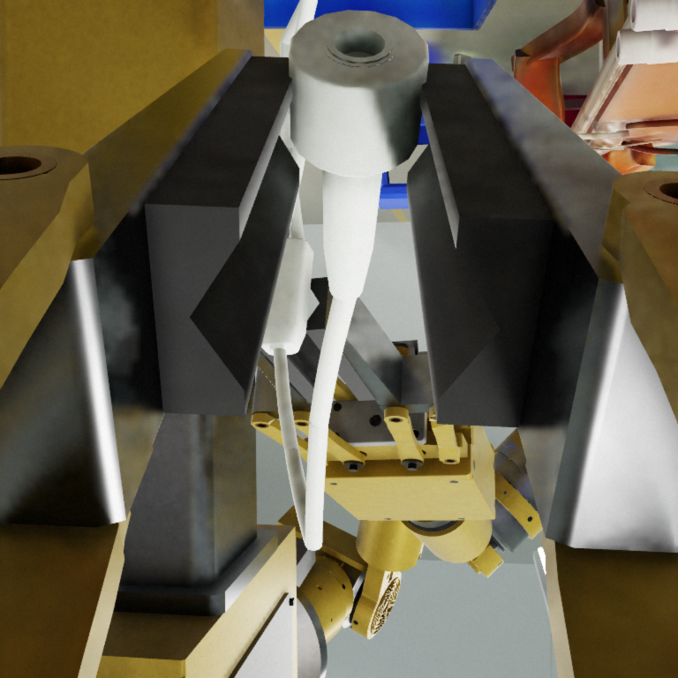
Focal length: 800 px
camera-nearest of the spot at pixel column 458, row 552 and the white big plug at pixel column 374, row 68 - The white big plug at pixel column 374, row 68.
depth margin the white cable at pixel column 332, row 343 over the spot at pixel column 300, row 48 - 5 cm.
nearer of the spot at pixel column 359, row 492 and the spot at pixel column 270, row 565 - The spot at pixel column 359, row 492.
depth reading for the spot at pixel column 195, row 139 - 8 cm.
the spot at pixel column 320, row 53 distance from viewpoint - 11 cm.
viewer distance to the spot at pixel column 310, row 37 - 11 cm.
real distance the white big plug at pixel column 374, row 68 to the white cable at pixel column 332, row 343 - 6 cm.
